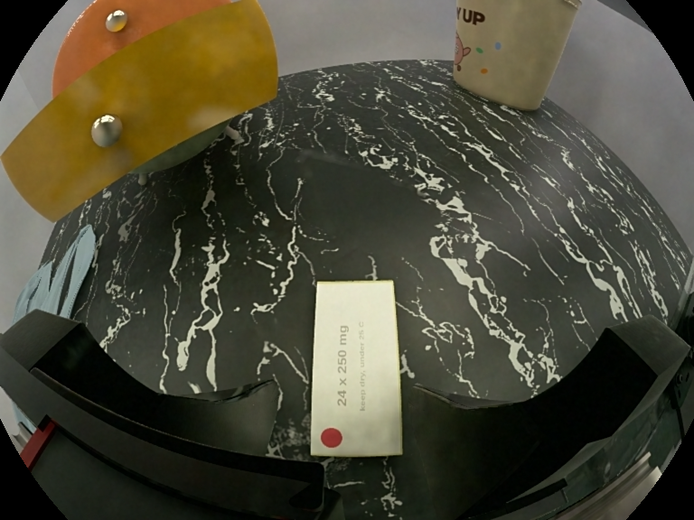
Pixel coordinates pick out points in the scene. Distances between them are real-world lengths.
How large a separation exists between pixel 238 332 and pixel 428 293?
0.138 m

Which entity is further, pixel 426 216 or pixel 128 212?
pixel 128 212

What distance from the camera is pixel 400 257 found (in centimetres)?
19.7

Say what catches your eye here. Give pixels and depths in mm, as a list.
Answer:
- pale blue strip (81, 245): 226 mm
- multicolored cylinder (117, 115): 102 mm

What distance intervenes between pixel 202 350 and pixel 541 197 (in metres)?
0.355

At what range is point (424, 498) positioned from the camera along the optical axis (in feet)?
0.350

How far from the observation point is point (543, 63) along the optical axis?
25.7 centimetres

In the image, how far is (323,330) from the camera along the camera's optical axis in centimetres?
14.9

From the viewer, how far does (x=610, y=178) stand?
0.260 m

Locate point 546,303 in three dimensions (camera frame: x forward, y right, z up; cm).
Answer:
(16.8, 16.1, -3.5)

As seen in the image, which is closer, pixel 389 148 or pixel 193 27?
pixel 193 27

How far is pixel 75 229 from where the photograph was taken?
0.250 meters

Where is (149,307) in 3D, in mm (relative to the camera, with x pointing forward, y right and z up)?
(182, -172, -41)

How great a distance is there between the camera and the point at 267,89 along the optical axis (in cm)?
15.6

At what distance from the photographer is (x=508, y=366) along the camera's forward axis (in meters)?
0.147

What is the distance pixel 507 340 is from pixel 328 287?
13.2 centimetres

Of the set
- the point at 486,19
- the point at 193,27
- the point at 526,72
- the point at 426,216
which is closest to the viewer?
the point at 193,27
